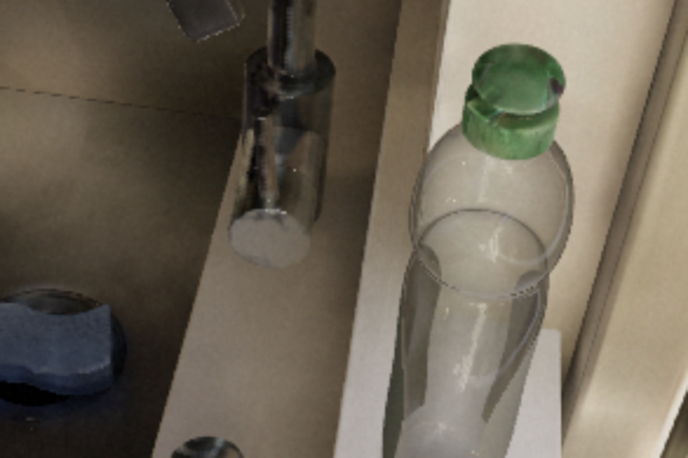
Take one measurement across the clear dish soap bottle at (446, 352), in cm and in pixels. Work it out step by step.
Physical span ≈ 4.6 cm
Edges: (394, 342), (527, 369)
Span in pixels = √((527 - 394)² + (369 - 342)²) = 136 px
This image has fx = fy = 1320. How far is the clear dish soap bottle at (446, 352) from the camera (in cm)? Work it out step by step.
Depth = focal length × physical span / span in pixels = 1320 × 4.6 / 136 = 44.6 cm
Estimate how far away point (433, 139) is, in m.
0.56
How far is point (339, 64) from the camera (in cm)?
95.3
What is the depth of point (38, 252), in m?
1.04
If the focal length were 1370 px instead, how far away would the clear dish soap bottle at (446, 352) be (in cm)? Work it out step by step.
Depth = focal length × physical span / span in pixels = 1370 × 4.6 / 136 = 46.3 cm
